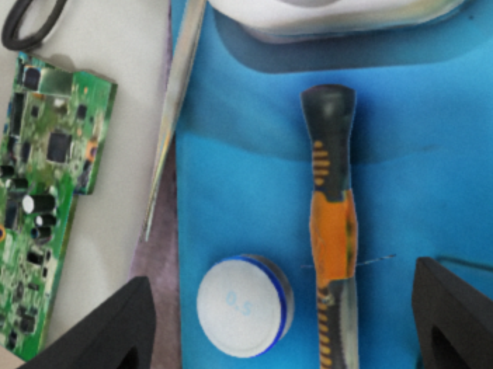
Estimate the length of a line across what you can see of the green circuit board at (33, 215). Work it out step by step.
True size ≈ 13.9 cm
Opposite edges: (3, 347), (67, 71)
Size in the image = √((67 - 3)² + (347 - 71)²) = 283 px
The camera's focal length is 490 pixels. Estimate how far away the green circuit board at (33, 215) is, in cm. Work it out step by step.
Depth = focal length × true size / size in the image = 490 × 13.9 / 283 = 24.1 cm
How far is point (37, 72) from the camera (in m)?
0.208
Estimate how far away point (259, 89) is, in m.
0.179
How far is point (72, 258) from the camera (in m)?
0.226
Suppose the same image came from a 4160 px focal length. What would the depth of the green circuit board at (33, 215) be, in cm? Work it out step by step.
Depth = focal length × true size / size in the image = 4160 × 13.9 / 283 = 204.3 cm
